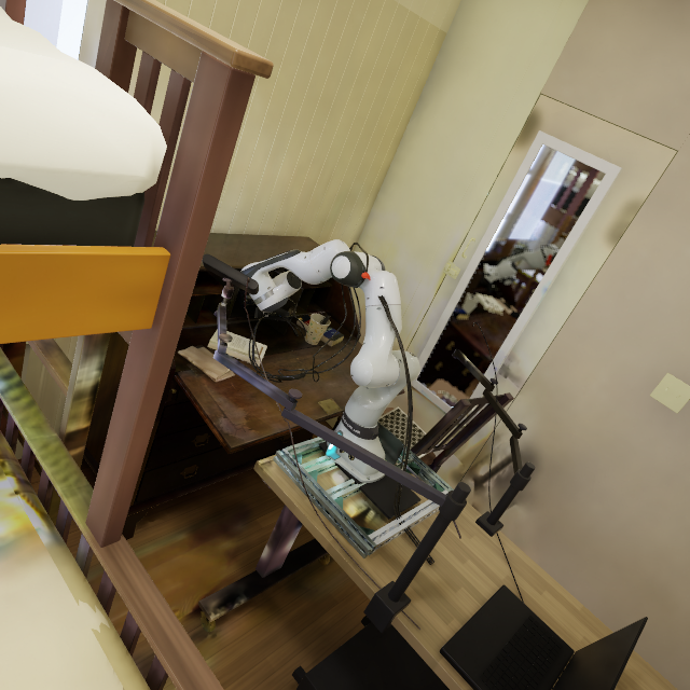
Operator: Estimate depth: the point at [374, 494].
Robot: ~5.7ft
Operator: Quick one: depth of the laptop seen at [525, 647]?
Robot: ~4.8ft
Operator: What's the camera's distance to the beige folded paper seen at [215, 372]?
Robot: ~6.1ft
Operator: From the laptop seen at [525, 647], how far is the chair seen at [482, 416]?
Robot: ~3.5ft
